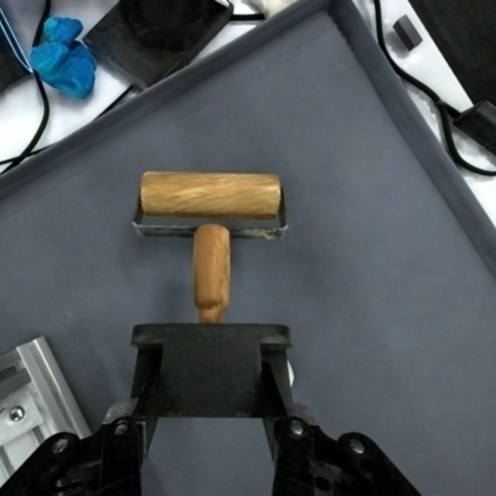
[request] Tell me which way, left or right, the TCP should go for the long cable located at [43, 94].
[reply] left
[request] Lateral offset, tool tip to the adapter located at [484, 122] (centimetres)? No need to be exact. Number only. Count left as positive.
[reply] -30
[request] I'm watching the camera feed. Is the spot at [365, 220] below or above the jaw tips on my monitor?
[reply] above
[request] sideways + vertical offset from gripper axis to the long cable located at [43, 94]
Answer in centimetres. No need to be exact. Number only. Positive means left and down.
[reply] 20, -23
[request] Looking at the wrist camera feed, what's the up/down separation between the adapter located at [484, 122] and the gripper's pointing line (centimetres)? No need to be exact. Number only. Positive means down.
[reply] -19
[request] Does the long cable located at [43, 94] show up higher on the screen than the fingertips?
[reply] yes
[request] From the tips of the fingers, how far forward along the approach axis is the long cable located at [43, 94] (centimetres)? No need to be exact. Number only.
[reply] 19
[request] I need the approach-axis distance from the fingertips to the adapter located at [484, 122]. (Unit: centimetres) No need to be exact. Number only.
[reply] 16
